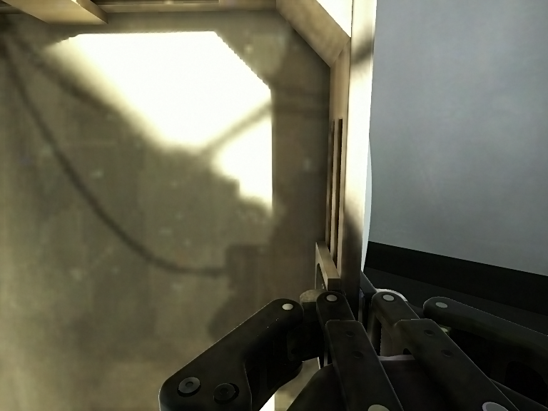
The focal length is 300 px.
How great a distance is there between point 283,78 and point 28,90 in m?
0.14

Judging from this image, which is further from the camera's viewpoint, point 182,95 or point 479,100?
point 479,100

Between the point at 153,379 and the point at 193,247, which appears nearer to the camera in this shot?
the point at 193,247

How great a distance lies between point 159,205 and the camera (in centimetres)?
17.6

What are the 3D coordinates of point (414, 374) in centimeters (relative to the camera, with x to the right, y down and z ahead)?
(3.9, 4.7, 8.4)

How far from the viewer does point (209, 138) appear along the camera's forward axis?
0.548ft

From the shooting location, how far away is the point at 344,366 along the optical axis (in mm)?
78

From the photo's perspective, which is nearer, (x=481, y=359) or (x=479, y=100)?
(x=481, y=359)

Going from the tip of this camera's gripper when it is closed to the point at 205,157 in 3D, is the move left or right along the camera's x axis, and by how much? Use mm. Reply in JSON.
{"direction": "left", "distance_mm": 73}

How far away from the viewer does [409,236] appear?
3.556 ft

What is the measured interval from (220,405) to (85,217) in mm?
152

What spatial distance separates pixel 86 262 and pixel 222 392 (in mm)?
152

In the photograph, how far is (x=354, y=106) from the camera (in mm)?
115

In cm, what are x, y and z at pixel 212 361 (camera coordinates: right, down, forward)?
(-1.7, 4.4, 8.6)

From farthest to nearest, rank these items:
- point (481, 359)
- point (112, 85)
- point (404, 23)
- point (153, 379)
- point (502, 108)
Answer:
point (404, 23) > point (502, 108) > point (153, 379) > point (112, 85) > point (481, 359)

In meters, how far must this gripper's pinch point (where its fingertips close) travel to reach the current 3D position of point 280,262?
0.03

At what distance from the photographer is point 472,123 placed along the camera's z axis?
806 mm

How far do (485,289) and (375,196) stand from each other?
1.520 feet

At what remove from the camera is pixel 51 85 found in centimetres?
16.3

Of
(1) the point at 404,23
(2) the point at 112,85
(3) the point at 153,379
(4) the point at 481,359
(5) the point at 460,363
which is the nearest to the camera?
(5) the point at 460,363

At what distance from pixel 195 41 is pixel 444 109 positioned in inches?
34.12

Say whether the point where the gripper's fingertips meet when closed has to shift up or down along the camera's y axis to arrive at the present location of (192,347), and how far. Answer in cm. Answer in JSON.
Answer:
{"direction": "down", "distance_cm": 5.1}

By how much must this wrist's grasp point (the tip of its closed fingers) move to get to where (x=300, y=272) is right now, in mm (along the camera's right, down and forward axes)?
(-18, 0, 16)

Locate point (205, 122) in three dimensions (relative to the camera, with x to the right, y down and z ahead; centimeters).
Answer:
(-3.7, -4.6, 16.5)

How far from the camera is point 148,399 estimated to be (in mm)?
207

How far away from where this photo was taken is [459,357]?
8.1 centimetres

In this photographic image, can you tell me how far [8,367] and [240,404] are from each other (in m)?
0.23
